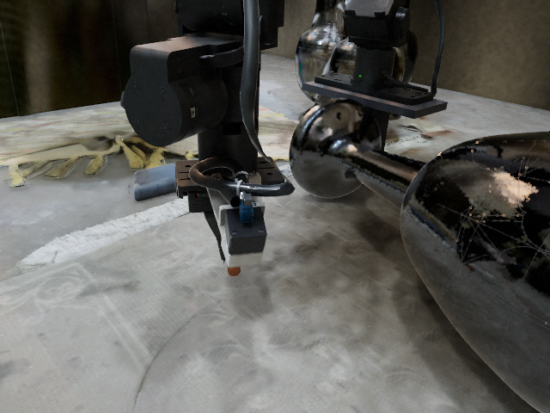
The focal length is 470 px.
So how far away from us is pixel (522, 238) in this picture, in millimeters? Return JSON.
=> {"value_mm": 326}
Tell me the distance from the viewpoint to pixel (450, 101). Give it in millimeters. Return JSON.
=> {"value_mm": 1469}
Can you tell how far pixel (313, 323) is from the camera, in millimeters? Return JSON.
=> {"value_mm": 487}
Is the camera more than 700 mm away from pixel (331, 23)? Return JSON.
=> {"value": true}
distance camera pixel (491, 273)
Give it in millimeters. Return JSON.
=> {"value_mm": 344}
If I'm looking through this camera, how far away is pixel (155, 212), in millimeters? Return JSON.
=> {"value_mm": 699}
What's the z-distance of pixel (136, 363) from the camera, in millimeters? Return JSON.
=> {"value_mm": 430}
